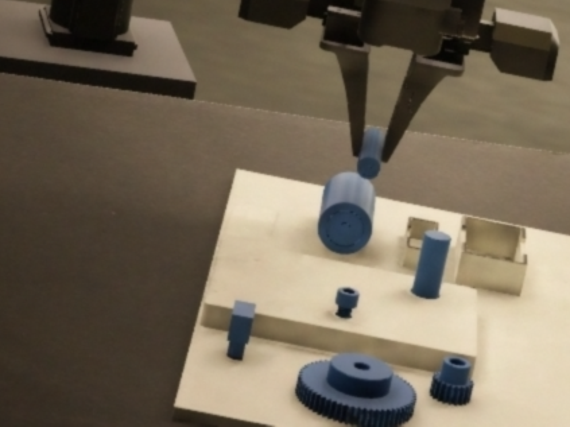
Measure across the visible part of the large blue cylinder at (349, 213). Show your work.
Physical size ≈ 3.2 cm
Edge pixels: (319, 210), (373, 216)
Apparent size = √((373 - 319)² + (216 - 210)²) = 54 px
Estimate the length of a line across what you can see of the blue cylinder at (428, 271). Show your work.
Physical size ≈ 3.9 cm
Edge pixels: (423, 298), (438, 231)
Apparent size = √((438 - 423)² + (298 - 231)²) = 69 px
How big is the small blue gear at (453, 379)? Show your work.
Physical size ≈ 2.6 cm
Edge pixels: (448, 403), (458, 357)
Apparent size = √((458 - 448)² + (403 - 357)²) = 47 px
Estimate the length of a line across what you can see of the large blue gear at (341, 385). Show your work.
Physical size ≈ 6.2 cm
Edge pixels: (298, 376), (415, 402)
Apparent size = √((415 - 298)² + (402 - 376)²) = 120 px
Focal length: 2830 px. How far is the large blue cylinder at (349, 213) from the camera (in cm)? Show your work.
Distance from the camera = focal length × physical size / apparent size = 2830 × 3.2 / 54 = 167.7 cm
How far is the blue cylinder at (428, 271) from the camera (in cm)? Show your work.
Distance from the camera = focal length × physical size / apparent size = 2830 × 3.9 / 69 = 160.0 cm
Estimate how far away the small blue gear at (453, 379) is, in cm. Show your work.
Distance from the camera = focal length × physical size / apparent size = 2830 × 2.6 / 47 = 156.6 cm
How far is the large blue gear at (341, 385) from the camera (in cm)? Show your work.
Distance from the camera = focal length × physical size / apparent size = 2830 × 6.2 / 120 = 146.2 cm
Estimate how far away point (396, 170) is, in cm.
187.0
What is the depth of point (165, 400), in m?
1.44
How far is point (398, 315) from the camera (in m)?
1.56
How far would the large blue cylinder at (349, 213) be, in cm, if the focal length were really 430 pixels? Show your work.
Distance from the camera = focal length × physical size / apparent size = 430 × 3.2 / 54 = 25.5 cm
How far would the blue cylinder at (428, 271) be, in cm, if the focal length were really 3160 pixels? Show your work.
Distance from the camera = focal length × physical size / apparent size = 3160 × 3.9 / 69 = 178.6 cm
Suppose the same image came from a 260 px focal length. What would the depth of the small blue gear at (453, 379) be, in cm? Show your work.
Distance from the camera = focal length × physical size / apparent size = 260 × 2.6 / 47 = 14.4 cm
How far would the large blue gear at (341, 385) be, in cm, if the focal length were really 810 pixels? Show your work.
Distance from the camera = focal length × physical size / apparent size = 810 × 6.2 / 120 = 41.9 cm
